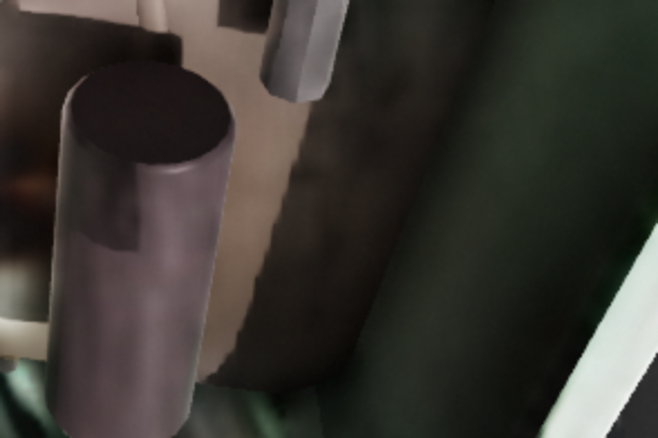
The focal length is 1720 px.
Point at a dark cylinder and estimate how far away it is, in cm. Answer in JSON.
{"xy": [157, 126], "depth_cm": 17.3}
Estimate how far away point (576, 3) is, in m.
0.162
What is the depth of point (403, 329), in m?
0.204
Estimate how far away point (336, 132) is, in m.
0.192
